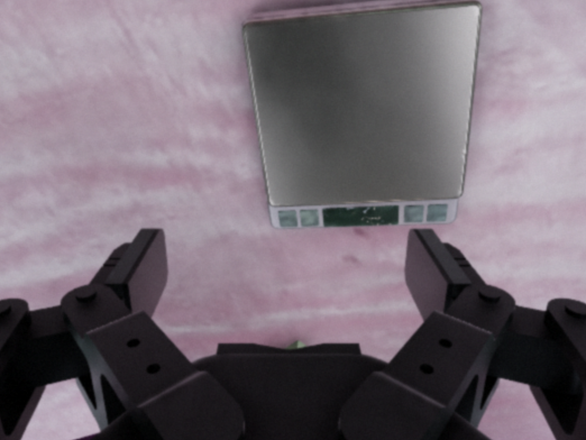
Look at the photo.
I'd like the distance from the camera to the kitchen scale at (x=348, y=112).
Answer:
0.202 m, roughly.
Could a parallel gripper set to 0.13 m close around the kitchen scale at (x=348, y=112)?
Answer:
yep
